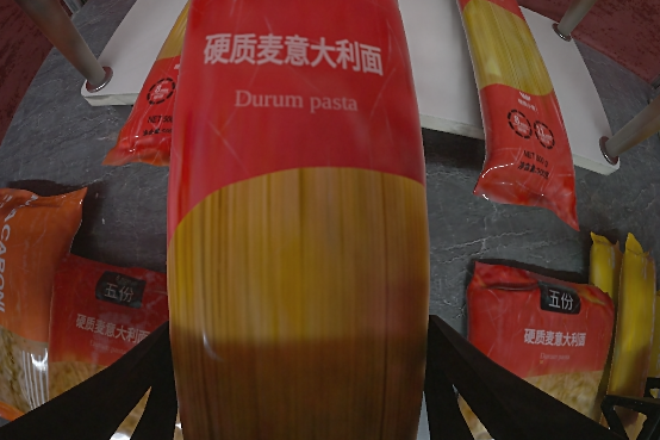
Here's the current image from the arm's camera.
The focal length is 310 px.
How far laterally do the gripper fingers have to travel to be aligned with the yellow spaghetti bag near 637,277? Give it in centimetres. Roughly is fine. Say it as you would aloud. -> right by twenty-nine centimetres
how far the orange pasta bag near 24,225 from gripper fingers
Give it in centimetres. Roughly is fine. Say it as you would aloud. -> twenty-six centimetres
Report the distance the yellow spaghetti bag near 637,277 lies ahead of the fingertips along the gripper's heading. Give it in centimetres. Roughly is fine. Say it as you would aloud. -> five centimetres
